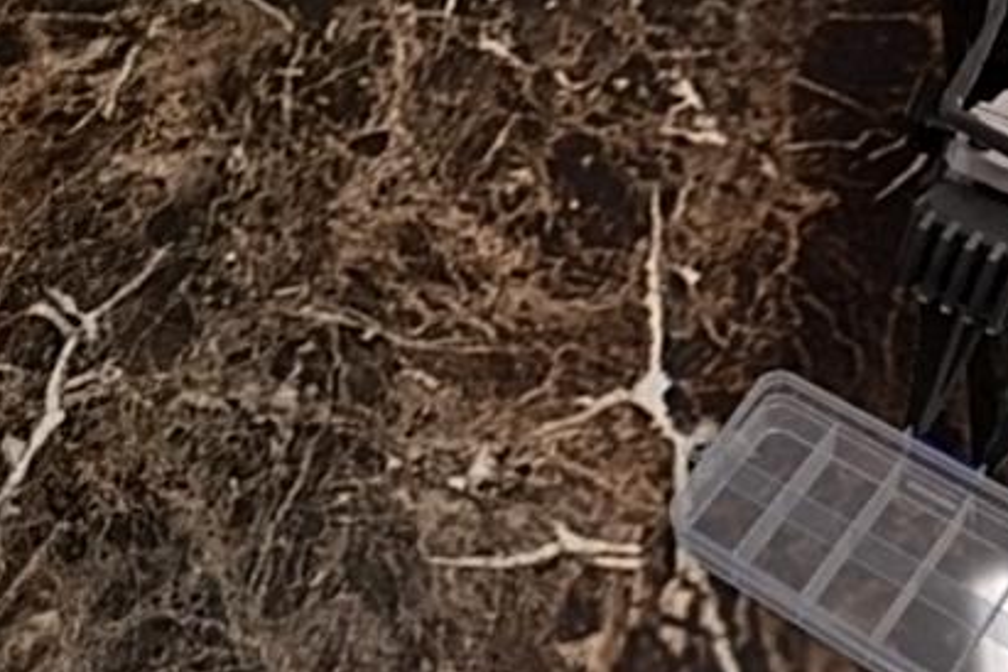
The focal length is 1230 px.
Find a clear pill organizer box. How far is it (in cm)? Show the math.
Pixel: (869, 557)
Edges: (823, 639), (942, 446)
Apparent size = sqrt((942 - 823)^2 + (639 - 446)^2) = 227 px
Actual size ≈ 7.0 cm
Depth = focal length * actual size / apparent size = 1230 * 7.0 / 227 = 37.9 cm
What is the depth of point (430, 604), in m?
0.399
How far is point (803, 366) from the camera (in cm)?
44.7
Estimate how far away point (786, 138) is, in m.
0.512
